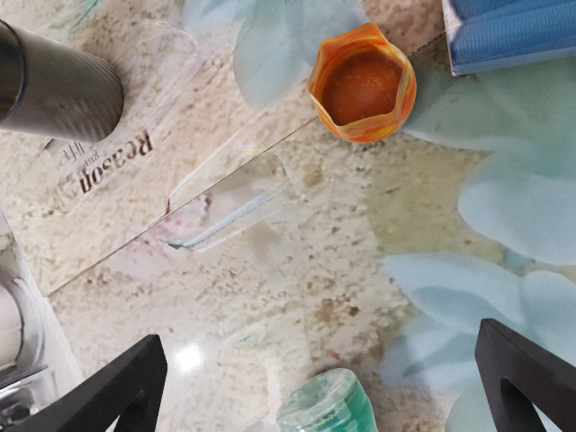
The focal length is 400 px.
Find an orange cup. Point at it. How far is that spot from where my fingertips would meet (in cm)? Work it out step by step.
Where the fingertips would meet: at (315, 342), depth ≈ 11.3 cm
Orange cup: at (350, 83), depth ≈ 29.2 cm
Forward = object depth - fingertip depth = 29.2 - 11.3 = 17.9 cm
Right of the fingertips ≈ 3.8 cm
Down from the fingertips ≈ -13.3 cm
Distance = √(forward² + right² + down²) = √(17.9² + 3.8² + (-13.3)²) = 22.6 cm
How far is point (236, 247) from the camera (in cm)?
33.1
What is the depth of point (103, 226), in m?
0.372
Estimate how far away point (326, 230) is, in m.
0.306
